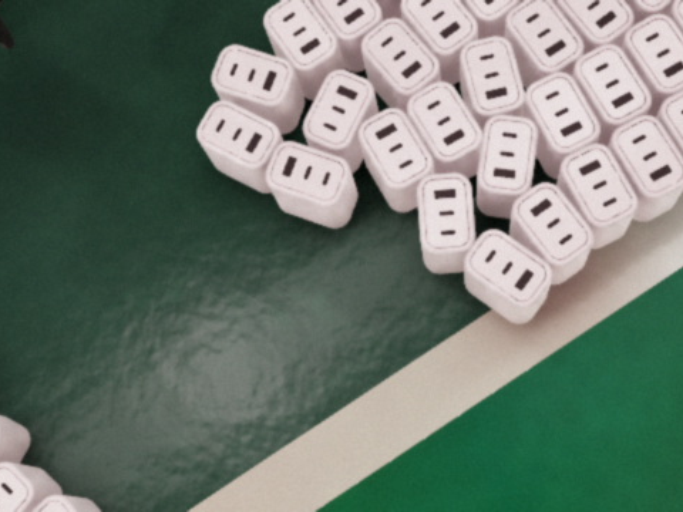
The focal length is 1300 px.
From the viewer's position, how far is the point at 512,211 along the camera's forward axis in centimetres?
69.0

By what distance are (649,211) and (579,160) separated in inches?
2.04

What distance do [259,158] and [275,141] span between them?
0.042 feet

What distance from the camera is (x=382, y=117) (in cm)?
70.9

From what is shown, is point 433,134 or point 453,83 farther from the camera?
point 453,83

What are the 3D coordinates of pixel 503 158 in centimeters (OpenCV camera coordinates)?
(8.6, -5.2, 69.6)

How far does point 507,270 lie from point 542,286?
0.066ft

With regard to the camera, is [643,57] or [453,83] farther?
[453,83]

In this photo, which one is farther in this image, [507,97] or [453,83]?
[453,83]

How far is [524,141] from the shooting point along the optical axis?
69.7cm

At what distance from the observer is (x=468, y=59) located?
71.0cm

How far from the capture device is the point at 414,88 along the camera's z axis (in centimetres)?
70.9

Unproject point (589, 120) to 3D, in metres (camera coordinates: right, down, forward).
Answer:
(0.133, -0.073, 0.696)

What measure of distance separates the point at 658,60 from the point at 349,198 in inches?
7.19

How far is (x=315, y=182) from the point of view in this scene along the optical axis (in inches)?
27.69

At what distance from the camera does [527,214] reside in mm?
688

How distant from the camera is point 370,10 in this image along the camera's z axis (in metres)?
0.72

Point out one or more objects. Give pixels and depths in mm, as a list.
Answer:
- white adapter (650,175): 687 mm
